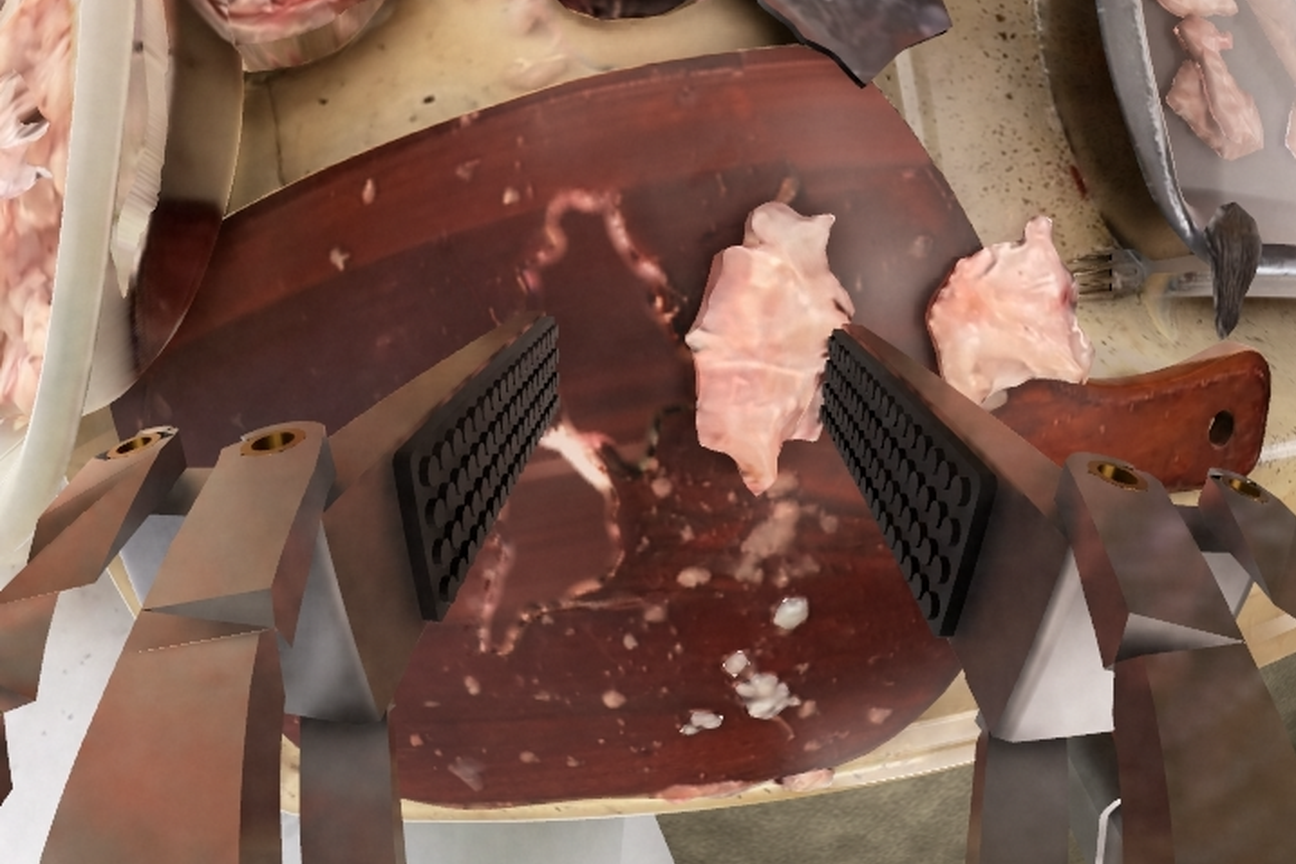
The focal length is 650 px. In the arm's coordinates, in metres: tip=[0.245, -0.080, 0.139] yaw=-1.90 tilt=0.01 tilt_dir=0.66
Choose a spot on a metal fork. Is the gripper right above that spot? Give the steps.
Metal fork: pixel (1130, 264)
Where the gripper would land: (692, 316)
Offset right in the image ≈ 0.234 m
Offset up in the image ≈ 0.038 m
Image right, in the arm's axes = (cos(yaw), sin(yaw)) = (cos(-1.90), sin(-1.90)) = (-0.323, -0.946)
Image up, in the arm's axes = (-sin(yaw), cos(yaw)) = (0.946, -0.323)
Move = offset right * image right + offset up * image up = 0.234 * (-0.323, -0.946) + 0.038 * (0.946, -0.323) = (-0.040, -0.234) m
Target = tip + move = (0.245, -0.080) + (-0.040, -0.234) = (0.205, -0.314) m
Length of the move = sqrt((-0.040)^2 + (-0.234)^2) = 0.237 m
Lined up (within 0.02 m)? 0.237 >= 0.02, so no
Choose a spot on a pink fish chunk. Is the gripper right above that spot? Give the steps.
Pink fish chunk: pixel (975, 322)
Where the gripper would land: (692, 316)
Offset right in the image ≈ 0.081 m
Offset up in the image ≈ 0.008 m
Image right, in the arm's axes = (cos(yaw), sin(yaw)) = (cos(-1.90), sin(-1.90)) = (-0.323, -0.946)
Image up, in the arm's axes = (-sin(yaw), cos(yaw)) = (0.946, -0.323)
Move = offset right * image right + offset up * image up = 0.081 * (-0.323, -0.946) + 0.008 * (0.946, -0.323) = (-0.019, -0.079) m
Target = tip + move = (0.245, -0.080) + (-0.019, -0.079) = (0.226, -0.159) m
Length of the move = sqrt((-0.019)^2 + (-0.079)^2) = 0.081 m
Lined up (within 0.02 m)? 0.081 >= 0.02, so no
